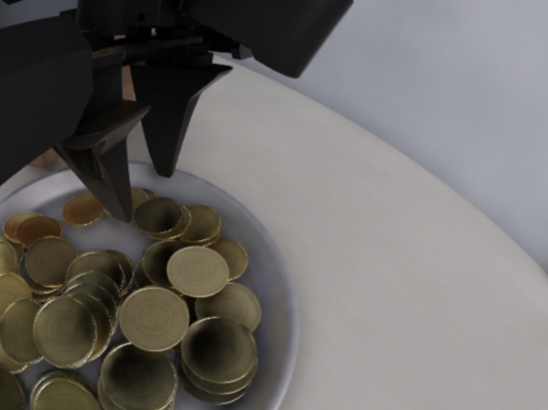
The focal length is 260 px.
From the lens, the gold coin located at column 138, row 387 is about 7.6 centimeters away.
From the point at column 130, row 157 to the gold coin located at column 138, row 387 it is 19.1 centimeters.
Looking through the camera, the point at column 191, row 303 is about 12.0 centimeters away.
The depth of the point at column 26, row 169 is 15.3 centimeters.
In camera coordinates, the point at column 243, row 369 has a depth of 9.4 centimeters.
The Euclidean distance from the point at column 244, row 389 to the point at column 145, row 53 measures 15.1 centimeters.
